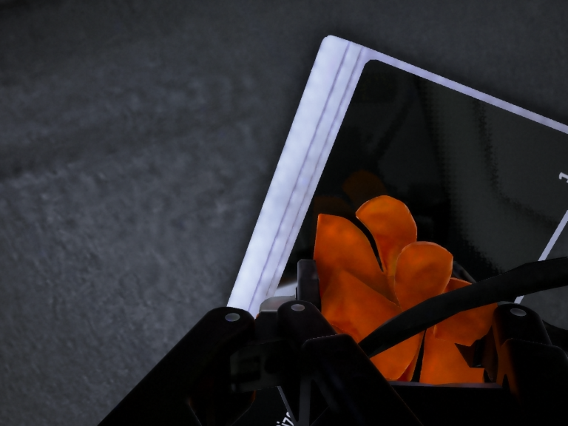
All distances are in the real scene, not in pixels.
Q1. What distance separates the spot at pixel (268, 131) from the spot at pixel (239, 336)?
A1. 4.0 inches

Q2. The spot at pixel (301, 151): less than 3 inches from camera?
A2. No

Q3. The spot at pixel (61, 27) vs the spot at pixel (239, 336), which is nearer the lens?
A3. The spot at pixel (239, 336)

